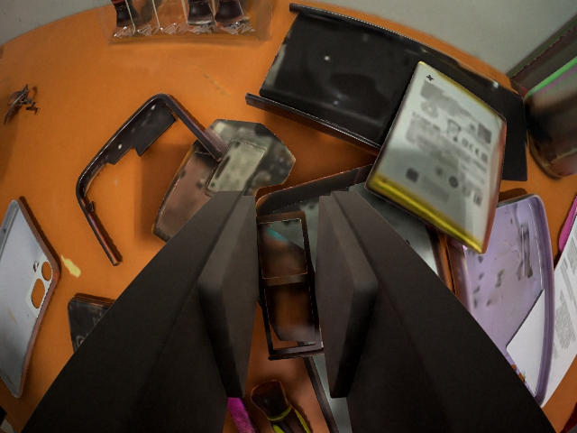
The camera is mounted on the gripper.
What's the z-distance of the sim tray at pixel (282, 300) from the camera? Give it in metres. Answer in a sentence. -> The sim tray at pixel (282, 300) appears at a camera distance of 0.069 m.
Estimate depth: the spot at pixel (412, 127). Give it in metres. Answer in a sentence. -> Seen from the camera, the spot at pixel (412, 127) lies at a depth of 0.113 m.
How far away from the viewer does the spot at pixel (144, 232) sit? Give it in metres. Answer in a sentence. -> The distance between the lens and the spot at pixel (144, 232) is 0.120 m.
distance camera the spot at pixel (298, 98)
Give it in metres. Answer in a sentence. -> The camera sees the spot at pixel (298, 98) at a depth of 0.124 m.
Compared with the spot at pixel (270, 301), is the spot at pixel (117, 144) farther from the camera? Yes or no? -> Yes
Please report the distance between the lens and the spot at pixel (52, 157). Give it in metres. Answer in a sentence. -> The camera is separated from the spot at pixel (52, 157) by 0.124 m.
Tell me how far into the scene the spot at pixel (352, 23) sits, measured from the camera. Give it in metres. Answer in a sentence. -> The camera is separated from the spot at pixel (352, 23) by 0.130 m.
